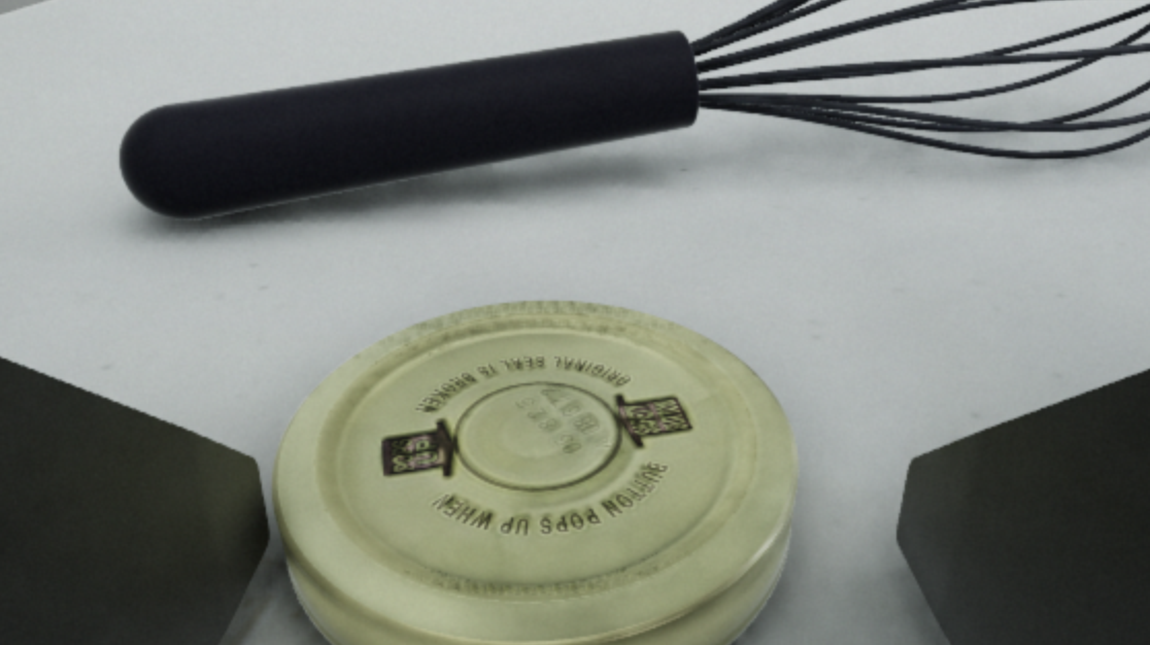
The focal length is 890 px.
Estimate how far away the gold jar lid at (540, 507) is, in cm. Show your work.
Real size ≈ 5.9 cm
Edges: (274, 507), (793, 507)
Apparent size = 793 − 274 = 519 px
Distance from the camera = focal length × real size ÷ apparent size = 890 × 5.9 ÷ 519 = 10.1 cm
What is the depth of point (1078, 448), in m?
0.069
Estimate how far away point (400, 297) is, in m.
0.163
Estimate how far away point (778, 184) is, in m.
0.203
